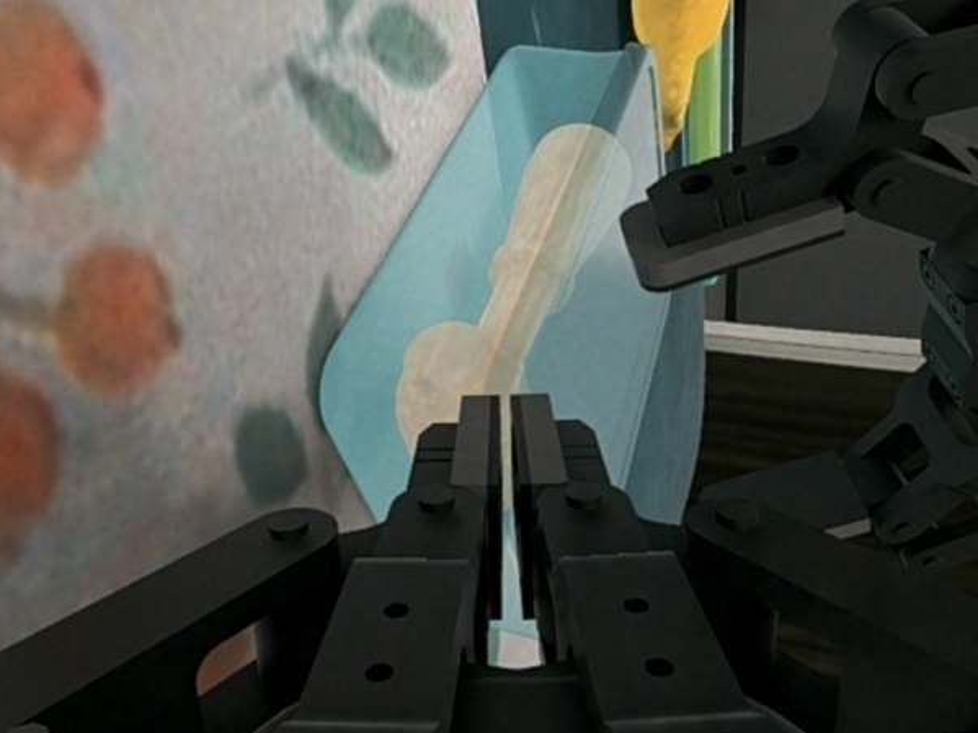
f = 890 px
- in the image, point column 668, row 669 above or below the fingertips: below
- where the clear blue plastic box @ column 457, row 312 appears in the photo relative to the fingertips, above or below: above
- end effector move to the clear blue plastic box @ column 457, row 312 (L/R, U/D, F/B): left by 9 millimeters, up by 17 millimeters, forward by 33 millimeters
